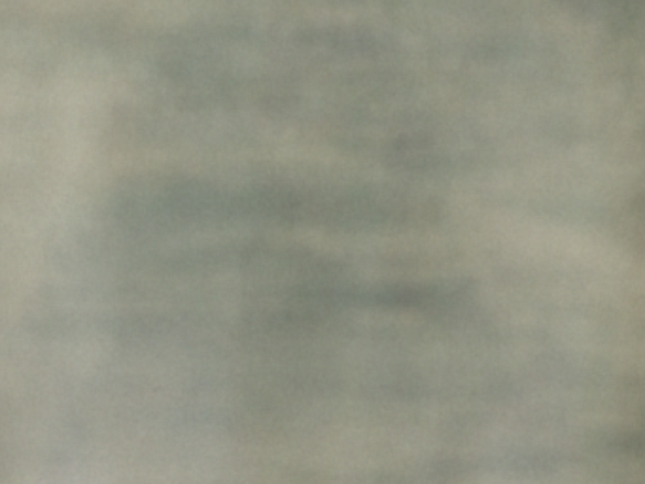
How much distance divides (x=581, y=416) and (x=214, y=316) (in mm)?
94

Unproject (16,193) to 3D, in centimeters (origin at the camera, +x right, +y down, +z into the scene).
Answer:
(-6.4, -1.0, 36.4)

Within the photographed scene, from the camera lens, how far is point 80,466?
38.4 cm

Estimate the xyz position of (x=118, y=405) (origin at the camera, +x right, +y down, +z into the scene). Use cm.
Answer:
(-4.5, 3.6, 38.3)

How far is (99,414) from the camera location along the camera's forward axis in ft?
1.254

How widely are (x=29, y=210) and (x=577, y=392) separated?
0.137m

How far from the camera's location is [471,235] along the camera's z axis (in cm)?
39.2

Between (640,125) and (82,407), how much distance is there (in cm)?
14.1

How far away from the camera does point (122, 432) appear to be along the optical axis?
0.385 metres

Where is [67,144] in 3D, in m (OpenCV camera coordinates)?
(-0.053, -0.020, 0.364)

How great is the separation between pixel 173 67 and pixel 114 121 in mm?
17

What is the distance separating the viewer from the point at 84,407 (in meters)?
0.381

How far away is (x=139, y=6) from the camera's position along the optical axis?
1.178ft

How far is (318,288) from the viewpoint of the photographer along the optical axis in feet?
1.267

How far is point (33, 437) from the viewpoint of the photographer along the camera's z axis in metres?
0.380

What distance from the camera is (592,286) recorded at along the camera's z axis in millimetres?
403
